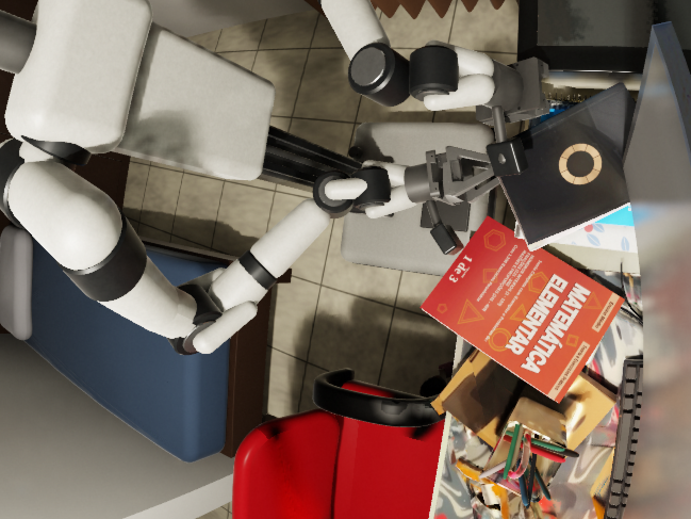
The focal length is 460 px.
A string stretched from the red book at pixel (514, 312) to point (119, 335) would measure 1534 millimetres.
In the real scene, point (117, 306) and the curved grey monitor at pixel (674, 502) are separated by 537 millimetres, point to point.
Measured point to point, point (662, 495) and point (609, 475) are 386 millimetres apart.
Out of the curved grey monitor at pixel (674, 502) and the red book at pixel (514, 312), closest to the camera is the curved grey monitor.
The camera depth at point (108, 243) is 400 millimetres.
